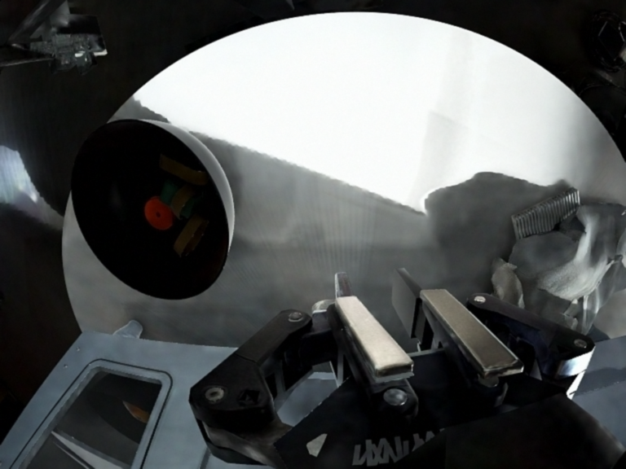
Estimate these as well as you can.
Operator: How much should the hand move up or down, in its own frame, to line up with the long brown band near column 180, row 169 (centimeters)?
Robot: Shift 6.1 centimeters up.
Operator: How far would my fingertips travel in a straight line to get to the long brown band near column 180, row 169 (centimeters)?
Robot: The long brown band near column 180, row 169 is 19.2 centimeters away.
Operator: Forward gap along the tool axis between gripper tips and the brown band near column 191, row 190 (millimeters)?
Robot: Approx. 103 millimeters.
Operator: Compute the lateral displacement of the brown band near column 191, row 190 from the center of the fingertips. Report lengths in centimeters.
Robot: Close to 13.4 centimeters left.
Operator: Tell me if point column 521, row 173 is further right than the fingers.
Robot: yes
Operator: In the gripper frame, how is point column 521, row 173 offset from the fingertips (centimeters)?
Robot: Move 16.3 centimeters right, 6.4 centimeters up and 8.9 centimeters forward.
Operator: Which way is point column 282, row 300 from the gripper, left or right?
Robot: My answer: left.
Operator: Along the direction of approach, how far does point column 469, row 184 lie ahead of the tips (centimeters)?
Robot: Approx. 10.0 centimeters.
